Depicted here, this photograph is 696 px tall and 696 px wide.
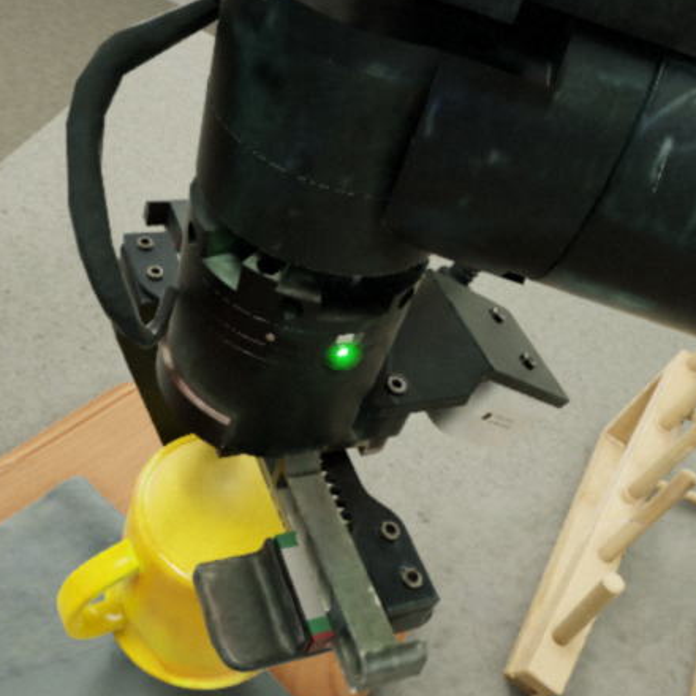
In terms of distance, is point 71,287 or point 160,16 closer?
point 160,16

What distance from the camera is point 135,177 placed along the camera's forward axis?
0.65m

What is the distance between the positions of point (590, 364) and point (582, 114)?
0.60 metres

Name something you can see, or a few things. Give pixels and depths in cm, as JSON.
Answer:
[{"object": "wooden dish rack", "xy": [606, 502], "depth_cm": 48.9}]

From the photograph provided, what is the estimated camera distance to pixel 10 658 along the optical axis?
0.32 m

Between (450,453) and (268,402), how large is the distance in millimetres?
383

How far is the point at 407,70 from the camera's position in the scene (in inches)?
5.34

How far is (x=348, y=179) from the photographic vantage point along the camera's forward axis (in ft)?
0.49

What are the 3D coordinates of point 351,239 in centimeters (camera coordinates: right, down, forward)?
(0.1, -2.1, 15.9)

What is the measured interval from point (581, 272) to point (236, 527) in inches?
6.24

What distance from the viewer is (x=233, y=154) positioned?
15.6cm

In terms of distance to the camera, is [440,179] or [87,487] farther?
[87,487]

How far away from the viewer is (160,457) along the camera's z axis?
0.916ft

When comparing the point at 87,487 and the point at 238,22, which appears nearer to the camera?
the point at 238,22

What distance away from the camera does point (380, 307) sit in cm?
18.2

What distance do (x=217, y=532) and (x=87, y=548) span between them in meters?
0.13

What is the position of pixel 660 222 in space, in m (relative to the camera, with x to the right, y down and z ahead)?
(0.052, -0.021, 0.142)

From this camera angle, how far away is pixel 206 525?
0.875 ft
